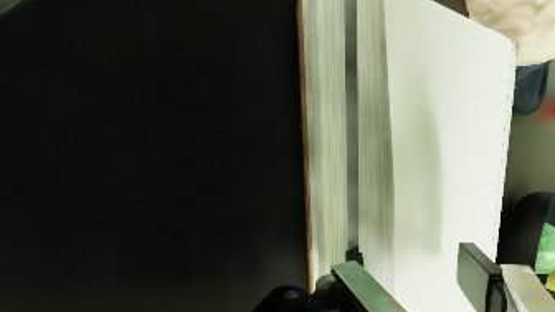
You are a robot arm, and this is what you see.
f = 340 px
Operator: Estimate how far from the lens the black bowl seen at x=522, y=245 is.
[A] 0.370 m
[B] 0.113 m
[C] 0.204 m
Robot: A
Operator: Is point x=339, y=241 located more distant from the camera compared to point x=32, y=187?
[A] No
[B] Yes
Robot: B
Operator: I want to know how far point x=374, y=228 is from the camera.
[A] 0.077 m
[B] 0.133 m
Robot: B
